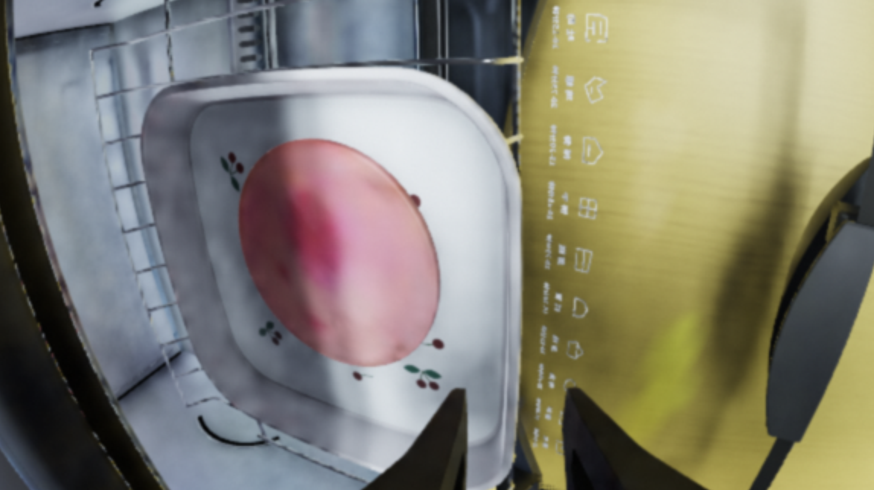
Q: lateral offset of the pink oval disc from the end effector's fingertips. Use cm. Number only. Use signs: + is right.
-6.0
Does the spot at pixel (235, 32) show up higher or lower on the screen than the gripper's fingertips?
higher
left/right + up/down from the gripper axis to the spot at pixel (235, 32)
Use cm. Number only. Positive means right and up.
-11.4, +9.2
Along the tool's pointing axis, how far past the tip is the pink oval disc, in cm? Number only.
5.0
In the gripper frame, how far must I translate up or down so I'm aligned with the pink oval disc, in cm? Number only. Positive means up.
+1.1
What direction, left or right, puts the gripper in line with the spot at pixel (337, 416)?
left
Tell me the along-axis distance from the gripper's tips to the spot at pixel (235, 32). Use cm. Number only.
10.3
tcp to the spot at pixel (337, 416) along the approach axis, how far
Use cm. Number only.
5.5
